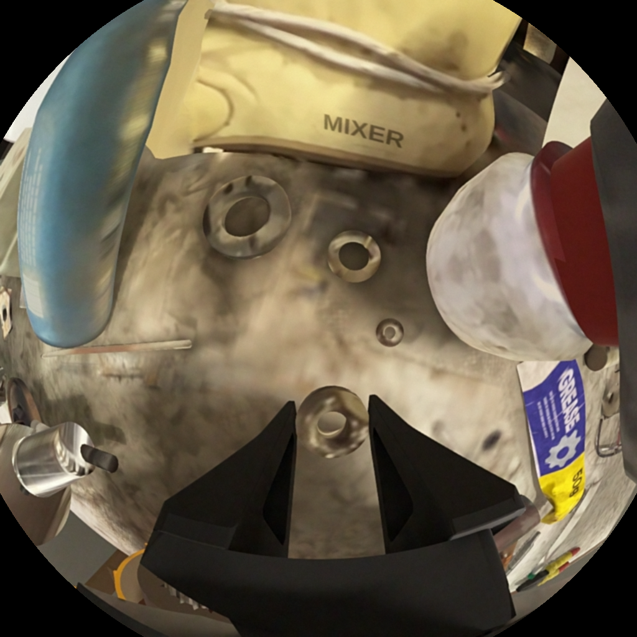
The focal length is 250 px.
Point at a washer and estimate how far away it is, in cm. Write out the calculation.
Position in the image: (371, 267)
Edges: (327, 256), (380, 256)
Apparent size = 380 - 327 = 53 px
Real size: about 3.4 cm
Depth = focal length * real size / apparent size = 250 * 3.4 / 53 = 16.0 cm
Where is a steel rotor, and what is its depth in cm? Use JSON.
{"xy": [74, 459], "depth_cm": 10.1}
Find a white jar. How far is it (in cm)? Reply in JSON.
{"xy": [520, 291], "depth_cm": 7.9}
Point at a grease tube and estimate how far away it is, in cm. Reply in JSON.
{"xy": [553, 443], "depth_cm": 13.2}
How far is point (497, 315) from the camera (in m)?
0.094
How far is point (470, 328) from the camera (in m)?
0.122
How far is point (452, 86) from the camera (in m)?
0.078
